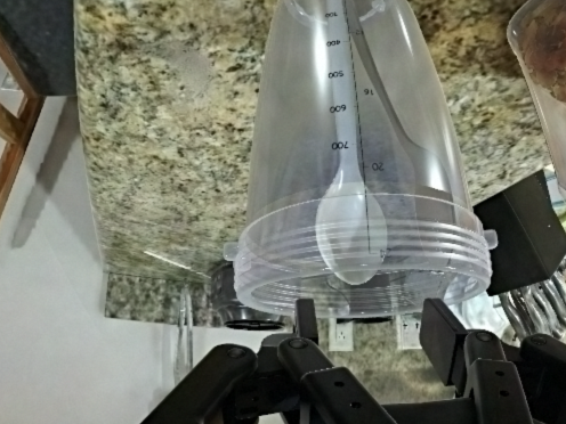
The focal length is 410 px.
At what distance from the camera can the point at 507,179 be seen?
451 mm

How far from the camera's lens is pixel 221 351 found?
11.4 cm

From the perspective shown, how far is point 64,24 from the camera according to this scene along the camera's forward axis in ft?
1.99

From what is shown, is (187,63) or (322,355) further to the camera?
(187,63)

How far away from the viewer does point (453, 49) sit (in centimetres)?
26.9

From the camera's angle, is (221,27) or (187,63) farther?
(187,63)

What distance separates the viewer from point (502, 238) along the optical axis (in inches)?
21.65

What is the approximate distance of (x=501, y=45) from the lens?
25.7 centimetres

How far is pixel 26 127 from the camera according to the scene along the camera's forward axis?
2.664 ft

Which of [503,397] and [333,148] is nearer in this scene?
[503,397]

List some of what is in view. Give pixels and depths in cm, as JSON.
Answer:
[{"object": "clear container", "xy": [382, 132], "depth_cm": 12.9}]

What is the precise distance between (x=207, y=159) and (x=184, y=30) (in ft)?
0.59

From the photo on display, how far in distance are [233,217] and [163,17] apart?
35.3 cm

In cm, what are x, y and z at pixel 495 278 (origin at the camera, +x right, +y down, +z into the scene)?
(33.5, 10.3, 58.5)

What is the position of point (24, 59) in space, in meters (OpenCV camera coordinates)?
(-0.523, -0.311, 0.685)

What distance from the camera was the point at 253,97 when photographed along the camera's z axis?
0.33 m

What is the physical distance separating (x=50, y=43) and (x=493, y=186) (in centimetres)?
77.1

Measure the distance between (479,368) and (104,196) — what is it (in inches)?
19.99
